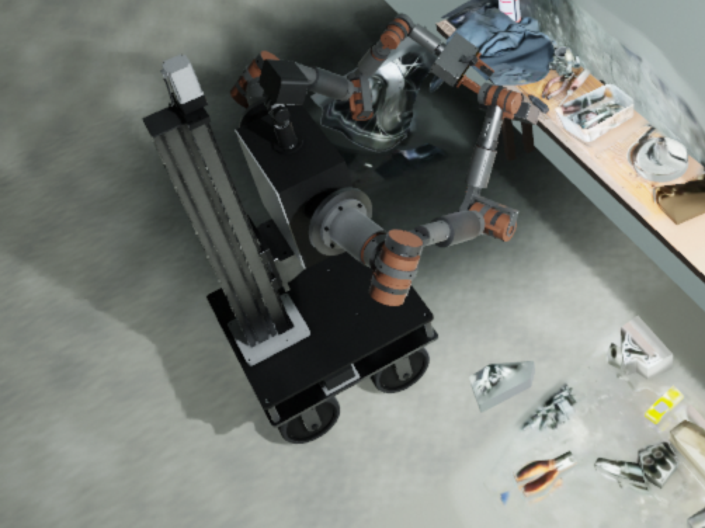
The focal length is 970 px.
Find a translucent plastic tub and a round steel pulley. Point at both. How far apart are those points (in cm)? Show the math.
Translucent plastic tub: pixel (565, 118), depth ≈ 280.6 cm
Round steel pulley: pixel (659, 157), depth ≈ 265.3 cm
Gap across the image ≈ 26.7 cm
Depth gap = 280.6 - 265.3 = 15.3 cm
Total distance = √(gap across the image² + depth gap²) = √(26.7² + 15.3²) = 30.8 cm
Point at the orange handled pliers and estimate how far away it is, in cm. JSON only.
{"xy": [547, 468], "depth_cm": 272.0}
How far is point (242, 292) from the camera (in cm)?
254.3
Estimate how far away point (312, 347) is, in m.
2.68
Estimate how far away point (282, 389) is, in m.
2.59
